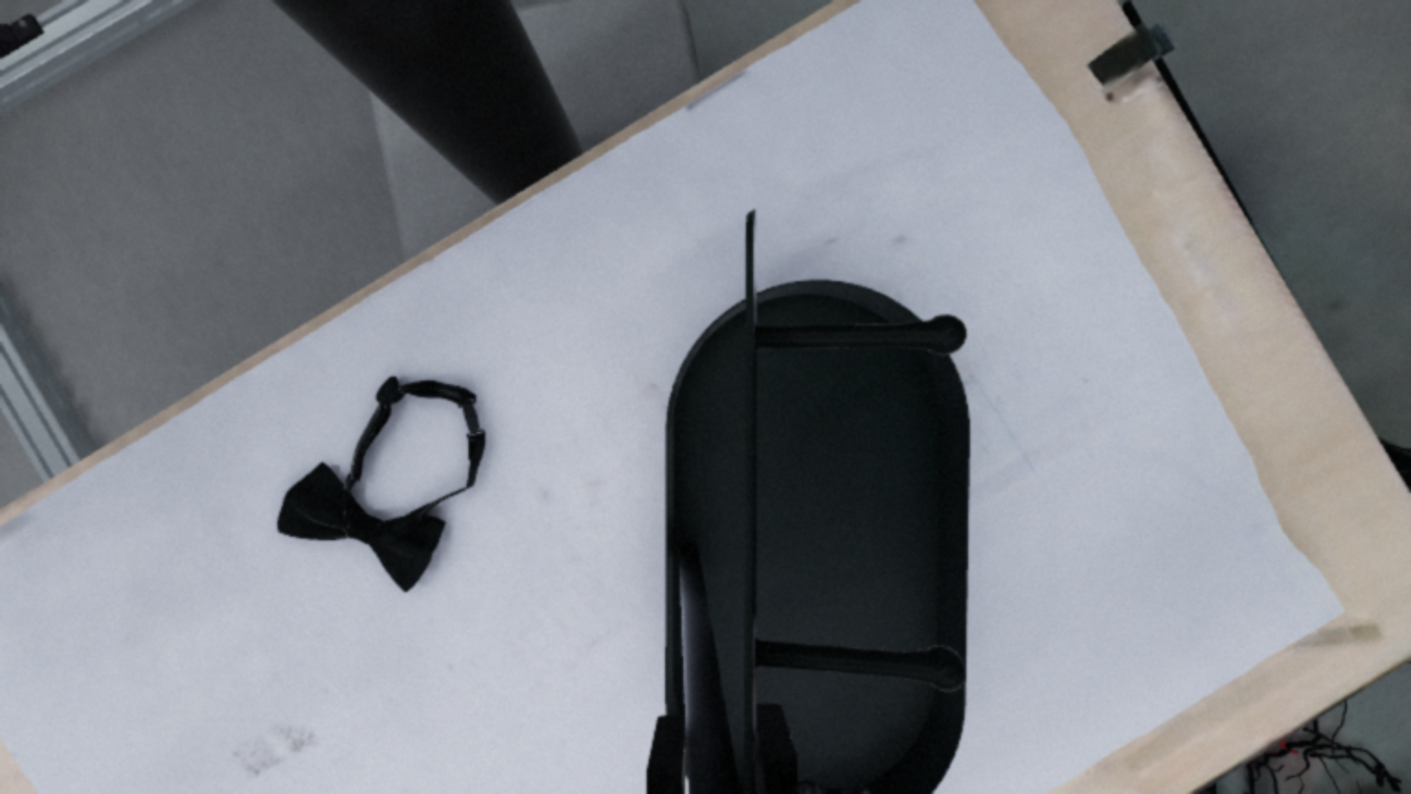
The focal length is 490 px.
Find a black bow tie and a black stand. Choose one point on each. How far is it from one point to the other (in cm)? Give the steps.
Black bow tie: pixel (397, 544), depth ~ 30.4 cm
Black stand: pixel (866, 528), depth ~ 28.3 cm
Gap across the image ~ 28.4 cm
Depth gap = 30.4 - 28.3 = 2.1 cm
Straight-line distance = sqrt(gap across the image**2 + depth gap**2) = sqrt(28.4**2 + 2.1**2) = 28.5 cm
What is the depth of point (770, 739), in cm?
11.4
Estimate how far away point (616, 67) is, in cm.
70.1
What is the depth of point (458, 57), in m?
0.331
